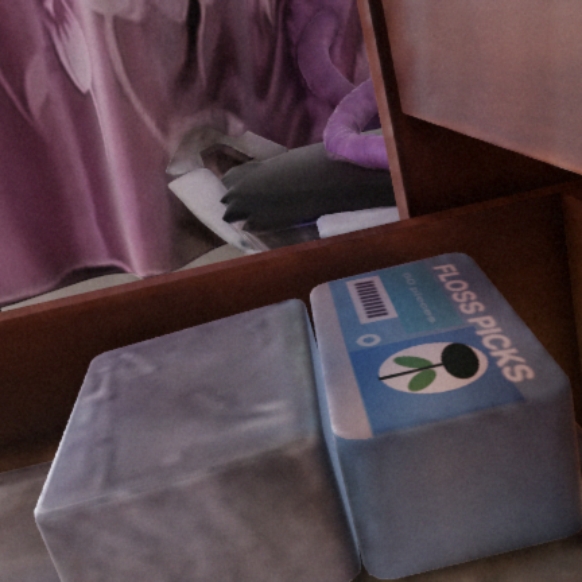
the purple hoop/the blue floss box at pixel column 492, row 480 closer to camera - The blue floss box.
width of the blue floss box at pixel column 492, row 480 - 4.7 centimetres.
